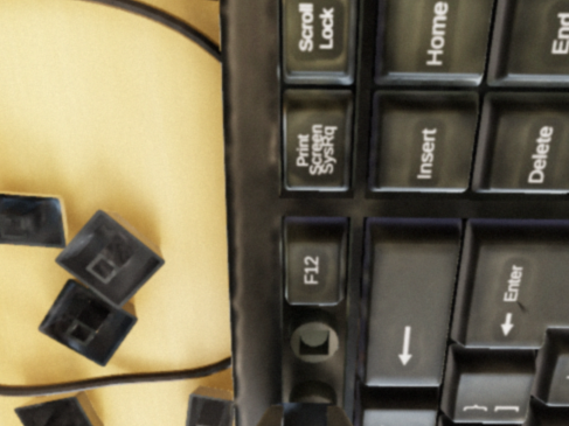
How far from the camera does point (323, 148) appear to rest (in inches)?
3.26

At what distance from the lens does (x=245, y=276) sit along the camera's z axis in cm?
9.6

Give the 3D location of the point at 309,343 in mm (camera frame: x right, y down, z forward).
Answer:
(5, 28, 106)

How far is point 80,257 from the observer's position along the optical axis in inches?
4.67

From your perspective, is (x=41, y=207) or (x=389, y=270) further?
(x=41, y=207)

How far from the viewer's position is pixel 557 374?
9.7 centimetres

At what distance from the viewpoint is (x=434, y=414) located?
102 millimetres

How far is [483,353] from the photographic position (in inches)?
3.96

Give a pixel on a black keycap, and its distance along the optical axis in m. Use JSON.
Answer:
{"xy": [217, 410], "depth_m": 0.130}

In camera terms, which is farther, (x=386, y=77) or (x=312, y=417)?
(x=312, y=417)

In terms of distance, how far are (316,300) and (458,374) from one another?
3.4 centimetres

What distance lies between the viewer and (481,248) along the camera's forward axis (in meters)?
0.088

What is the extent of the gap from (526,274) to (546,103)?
31mm

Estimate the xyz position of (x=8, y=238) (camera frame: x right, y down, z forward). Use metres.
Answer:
(-0.058, 0.005, 0.109)

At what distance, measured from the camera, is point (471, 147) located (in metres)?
0.082

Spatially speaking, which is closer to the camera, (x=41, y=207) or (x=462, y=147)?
(x=462, y=147)

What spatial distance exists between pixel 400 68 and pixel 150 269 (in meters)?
0.070

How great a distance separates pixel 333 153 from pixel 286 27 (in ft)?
0.069
